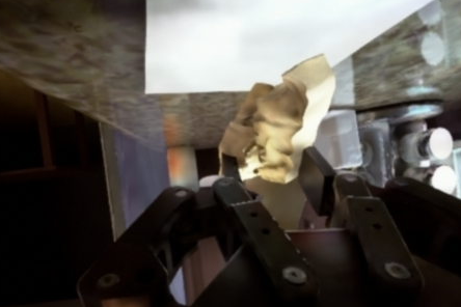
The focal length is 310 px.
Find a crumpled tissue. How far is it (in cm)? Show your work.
Location: (277, 132)
Edges: (245, 98), (316, 132)
Apparent size = √((316 − 245)² + (132 − 98)²) = 79 px
Actual size ≈ 4.2 cm
Depth = focal length × actual size ÷ apparent size = 310 × 4.2 ÷ 79 = 16.5 cm
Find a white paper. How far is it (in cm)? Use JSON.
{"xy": [238, 25], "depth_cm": 16.5}
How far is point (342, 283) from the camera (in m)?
0.08
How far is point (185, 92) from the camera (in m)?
0.29
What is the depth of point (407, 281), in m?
0.07
